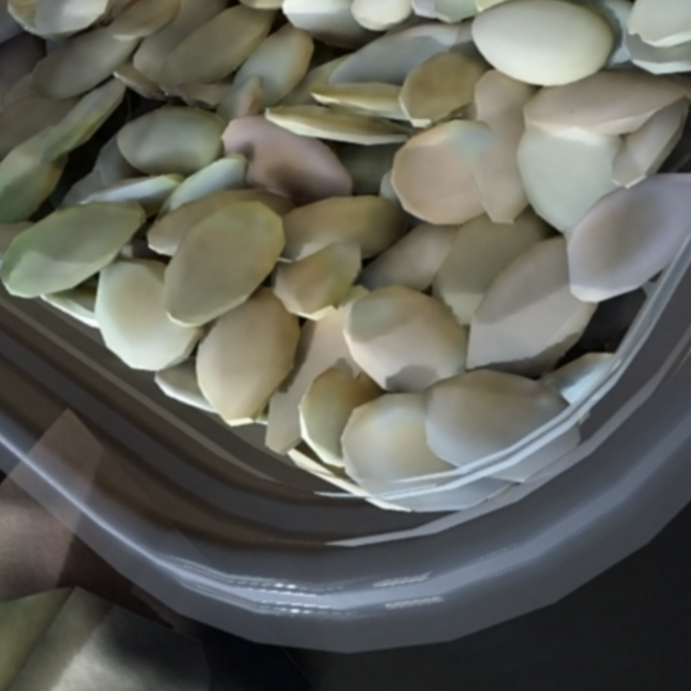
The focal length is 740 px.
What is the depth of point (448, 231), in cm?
8.3
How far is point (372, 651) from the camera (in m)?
0.109
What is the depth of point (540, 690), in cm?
10.1
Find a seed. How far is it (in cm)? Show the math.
Location: (563, 57)
Edges: (474, 40), (615, 40)
Apparent size = 615 − 474 = 141 px
True size ≈ 1.6 cm
Depth = focal length × true size ÷ apparent size = 740 × 1.6 ÷ 141 = 8.4 cm
